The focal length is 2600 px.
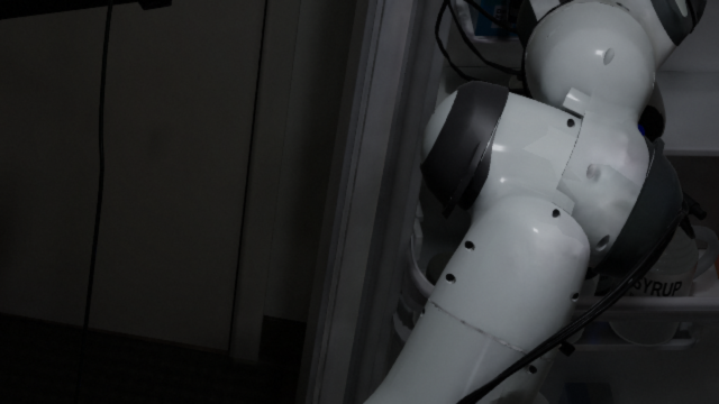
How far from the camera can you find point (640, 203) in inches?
81.13

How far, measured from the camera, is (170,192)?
3.52 metres

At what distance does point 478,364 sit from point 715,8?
103.5cm

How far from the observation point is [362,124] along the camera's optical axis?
2.98 metres

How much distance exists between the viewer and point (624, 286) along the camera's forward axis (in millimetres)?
1989

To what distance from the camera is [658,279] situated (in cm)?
304.3

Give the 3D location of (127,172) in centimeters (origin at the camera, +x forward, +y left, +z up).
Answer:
(350.7, 31.3, 4.0)

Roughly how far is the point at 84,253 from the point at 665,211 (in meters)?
1.68

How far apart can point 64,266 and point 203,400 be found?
27.1 cm

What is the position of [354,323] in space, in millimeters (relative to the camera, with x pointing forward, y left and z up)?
(3196, 6, -150)

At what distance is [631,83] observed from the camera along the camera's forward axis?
2.11m

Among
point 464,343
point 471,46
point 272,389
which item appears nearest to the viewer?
point 464,343

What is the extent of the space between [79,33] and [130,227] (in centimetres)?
34.5

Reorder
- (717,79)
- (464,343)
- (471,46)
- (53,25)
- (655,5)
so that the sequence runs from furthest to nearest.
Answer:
(53,25) → (717,79) → (471,46) → (655,5) → (464,343)

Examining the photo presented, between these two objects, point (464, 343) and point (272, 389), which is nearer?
point (464, 343)

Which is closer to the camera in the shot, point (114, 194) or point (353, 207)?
point (353, 207)

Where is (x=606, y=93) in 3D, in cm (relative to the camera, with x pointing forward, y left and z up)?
(210.5, -20.0, 8.8)

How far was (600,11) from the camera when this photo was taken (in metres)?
2.16

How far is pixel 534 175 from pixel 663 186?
0.356 feet

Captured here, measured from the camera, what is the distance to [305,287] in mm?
3603

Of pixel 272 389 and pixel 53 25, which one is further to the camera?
pixel 272 389

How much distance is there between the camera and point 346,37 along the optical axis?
3.28 meters

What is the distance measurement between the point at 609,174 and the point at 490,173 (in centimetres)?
9.7
